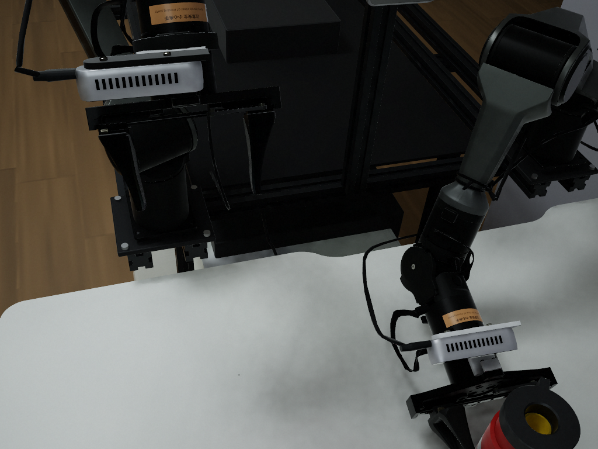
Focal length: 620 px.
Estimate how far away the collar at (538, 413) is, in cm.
55.5
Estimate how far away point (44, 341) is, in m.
0.736
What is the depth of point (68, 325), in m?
0.755
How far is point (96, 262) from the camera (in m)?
1.845
